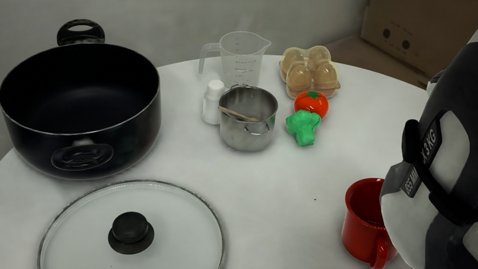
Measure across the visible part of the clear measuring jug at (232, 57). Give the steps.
Real span ≈ 11.2 cm
Edge pixels: (202, 47), (260, 66)
Apparent span = √((260 - 202)² + (66 - 47)²) = 61 px
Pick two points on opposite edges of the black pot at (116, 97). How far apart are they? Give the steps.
Real span ≈ 25.7 cm
Edge pixels: (24, 159), (144, 55)
Apparent span = √((144 - 24)² + (159 - 55)²) = 159 px
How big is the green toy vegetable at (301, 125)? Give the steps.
Real span ≈ 5.2 cm
Edge pixels: (297, 140), (306, 110)
Apparent span = √((306 - 297)² + (140 - 110)²) = 31 px
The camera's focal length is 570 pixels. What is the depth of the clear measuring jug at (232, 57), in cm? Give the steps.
Distance = focal length × real span / apparent span = 570 × 11.2 / 61 = 104.7 cm
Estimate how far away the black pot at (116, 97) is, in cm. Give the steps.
Distance = focal length × real span / apparent span = 570 × 25.7 / 159 = 92.1 cm
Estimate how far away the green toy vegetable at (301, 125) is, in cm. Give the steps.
Distance = focal length × real span / apparent span = 570 × 5.2 / 31 = 95.6 cm
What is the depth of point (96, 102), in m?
1.011
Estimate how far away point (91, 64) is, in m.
0.992
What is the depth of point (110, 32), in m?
1.201
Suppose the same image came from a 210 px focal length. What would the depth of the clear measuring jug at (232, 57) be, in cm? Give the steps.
Distance = focal length × real span / apparent span = 210 × 11.2 / 61 = 38.6 cm
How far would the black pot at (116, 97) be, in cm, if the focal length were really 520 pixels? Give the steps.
Distance = focal length × real span / apparent span = 520 × 25.7 / 159 = 84.1 cm
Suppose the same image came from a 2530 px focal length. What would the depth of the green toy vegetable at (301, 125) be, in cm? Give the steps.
Distance = focal length × real span / apparent span = 2530 × 5.2 / 31 = 424.4 cm
